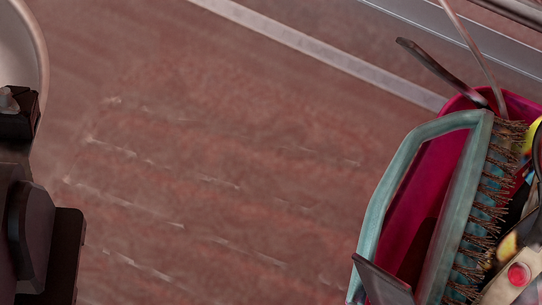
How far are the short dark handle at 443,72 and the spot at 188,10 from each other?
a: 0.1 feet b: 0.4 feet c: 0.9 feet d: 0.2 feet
c
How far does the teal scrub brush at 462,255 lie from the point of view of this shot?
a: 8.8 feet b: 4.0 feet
b
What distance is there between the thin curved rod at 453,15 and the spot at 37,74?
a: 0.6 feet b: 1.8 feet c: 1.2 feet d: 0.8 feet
c
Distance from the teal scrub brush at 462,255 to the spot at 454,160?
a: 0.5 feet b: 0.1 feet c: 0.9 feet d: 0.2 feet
a
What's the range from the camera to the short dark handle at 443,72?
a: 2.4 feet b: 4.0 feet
b
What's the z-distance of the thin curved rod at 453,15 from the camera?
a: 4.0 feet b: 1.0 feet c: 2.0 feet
a
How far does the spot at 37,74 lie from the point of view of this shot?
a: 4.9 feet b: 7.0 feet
a
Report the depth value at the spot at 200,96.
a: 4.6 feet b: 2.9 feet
a
